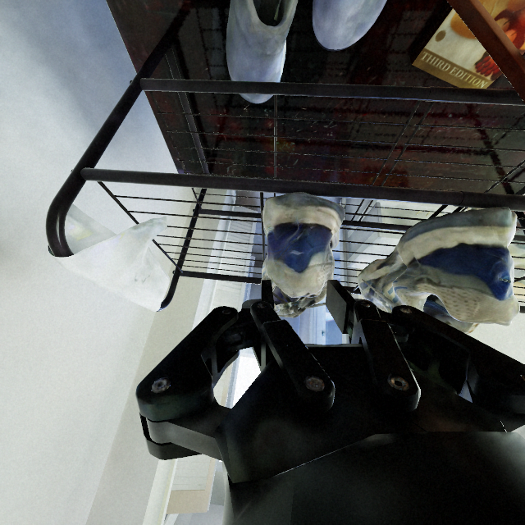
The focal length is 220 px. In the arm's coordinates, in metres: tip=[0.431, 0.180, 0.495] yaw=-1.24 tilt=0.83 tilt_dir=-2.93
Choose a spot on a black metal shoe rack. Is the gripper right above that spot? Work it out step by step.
Black metal shoe rack: pixel (105, 133)
Where the gripper would land: (312, 31)
Gap right in the picture ≈ -0.237 m
Gap up in the picture ≈ -0.016 m
Picture right, in the arm's axes = (cos(yaw), sin(yaw)) = (cos(-1.24), sin(-1.24)) = (0.325, -0.946)
Picture up, in the arm's axes = (-sin(yaw), cos(yaw)) = (0.946, 0.325)
Move = gap right × picture right + gap up × picture up = -0.237 × (0.325, -0.946) + (-0.016) × (0.946, 0.325) = (-0.092, 0.219) m
Target = tip + move = (0.431, 0.180) + (-0.092, 0.219) = (0.339, 0.399) m
Length of the move = √((-0.092)² + 0.219²) = 0.238 m
Lined up (within 0.02 m)? 0.238 ≥ 0.02, so no
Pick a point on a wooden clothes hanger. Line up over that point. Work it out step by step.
Wooden clothes hanger: pixel (470, 12)
Where the gripper would land: (312, 31)
Gap right in the picture ≈ 0.153 m
Gap up in the picture ≈ 0.065 m
Picture right, in the arm's axes = (cos(yaw), sin(yaw)) = (cos(-1.24), sin(-1.24)) = (0.325, -0.946)
Picture up, in the arm's axes = (-sin(yaw), cos(yaw)) = (0.946, 0.325)
Move = gap right × picture right + gap up × picture up = 0.153 × (0.325, -0.946) + 0.065 × (0.946, 0.325) = (0.111, -0.124) m
Target = tip + move = (0.431, 0.180) + (0.111, -0.124) = (0.542, 0.056) m
Length of the move = √(0.111² + (-0.124)²) = 0.166 m
Lined up before the move (within 0.02 m)? 0.166 ≥ 0.02, so no
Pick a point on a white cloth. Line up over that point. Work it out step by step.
White cloth: pixel (105, 267)
Where the gripper would land: (312, 31)
Gap right in the picture ≈ -0.221 m
Gap up in the picture ≈ -0.085 m
Picture right, in the arm's axes = (cos(yaw), sin(yaw)) = (cos(-1.24), sin(-1.24)) = (0.325, -0.946)
Picture up, in the arm's axes = (-sin(yaw), cos(yaw)) = (0.946, 0.325)
Move = gap right × picture right + gap up × picture up = -0.221 × (0.325, -0.946) + (-0.085) × (0.946, 0.325) = (-0.152, 0.181) m
Target = tip + move = (0.431, 0.180) + (-0.152, 0.181) = (0.279, 0.361) m
Length of the move = √((-0.152)² + 0.181²) = 0.236 m
Lined up before the move (within 0.02 m)? 0.236 ≥ 0.02, so no
